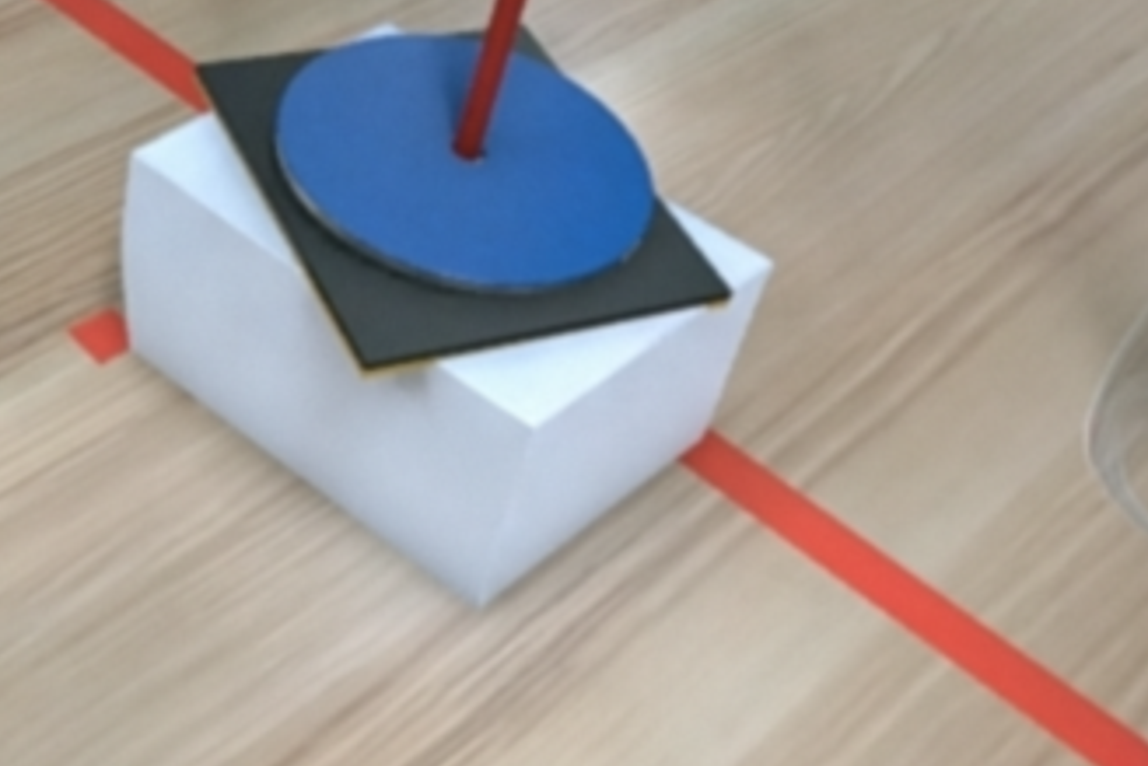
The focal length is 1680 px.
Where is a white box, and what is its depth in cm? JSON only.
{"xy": [463, 498], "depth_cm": 46.7}
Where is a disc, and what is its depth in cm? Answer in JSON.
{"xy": [379, 169], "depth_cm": 47.2}
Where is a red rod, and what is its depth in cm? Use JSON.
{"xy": [484, 99], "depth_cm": 46.9}
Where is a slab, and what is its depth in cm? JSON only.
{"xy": [390, 341], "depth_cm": 44.0}
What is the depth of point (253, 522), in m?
0.505
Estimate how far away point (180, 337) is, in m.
0.521
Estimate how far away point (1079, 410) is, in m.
0.585
